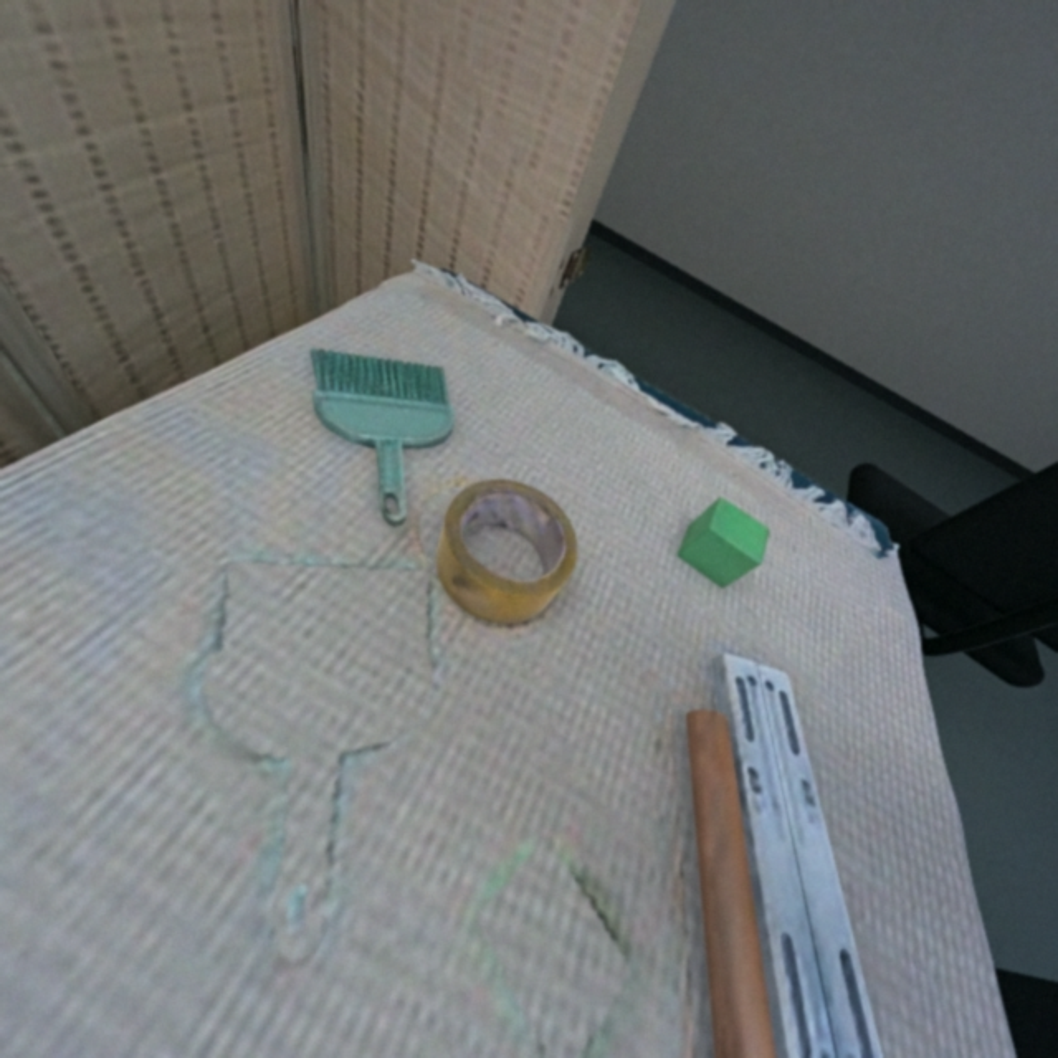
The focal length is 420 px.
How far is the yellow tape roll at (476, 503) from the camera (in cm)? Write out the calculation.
True size ≈ 10.6 cm
Opposite edges: (472, 614), (535, 489)
Size in the image = √((535 - 472)² + (614 - 489)²) = 140 px
Depth = focal length × true size / size in the image = 420 × 10.6 / 140 = 31.8 cm
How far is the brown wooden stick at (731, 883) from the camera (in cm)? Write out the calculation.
True size ≈ 2.9 cm
Opposite edges: (699, 888), (752, 881)
Size in the image = √((752 - 699)² + (888 - 881)²) = 53 px
Depth = focal length × true size / size in the image = 420 × 2.9 / 53 = 23.0 cm
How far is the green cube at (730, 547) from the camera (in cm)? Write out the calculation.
True size ≈ 7.5 cm
Opposite edges: (693, 520), (757, 567)
Size in the image = √((757 - 693)² + (567 - 520)²) = 79 px
Depth = focal length × true size / size in the image = 420 × 7.5 / 79 = 39.9 cm
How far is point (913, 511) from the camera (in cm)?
111.8
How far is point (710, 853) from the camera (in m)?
0.243
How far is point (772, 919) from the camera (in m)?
0.239
